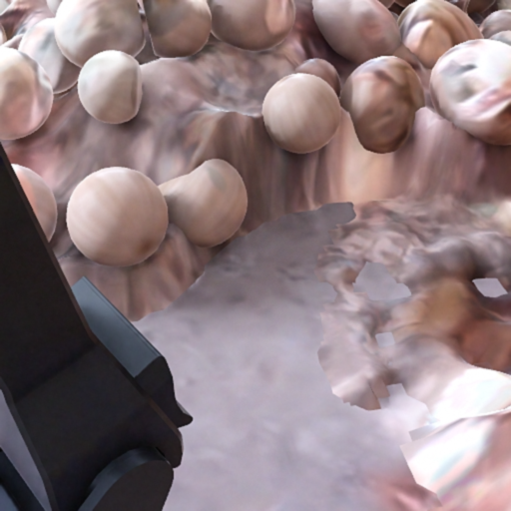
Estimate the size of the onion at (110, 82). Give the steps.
True size ≈ 4.8 cm
Edges: (110, 51), (110, 123)
Size in pixels = 123 - 51 = 72 px
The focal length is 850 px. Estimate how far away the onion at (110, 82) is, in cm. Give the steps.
Depth = focal length · true size / size in pixels = 850 · 4.8 / 72 = 56.7 cm
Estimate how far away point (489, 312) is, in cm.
57.9
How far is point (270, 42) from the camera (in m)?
0.67
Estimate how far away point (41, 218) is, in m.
0.56
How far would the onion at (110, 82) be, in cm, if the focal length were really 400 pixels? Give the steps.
Depth = focal length · true size / size in pixels = 400 · 4.8 / 72 = 26.7 cm
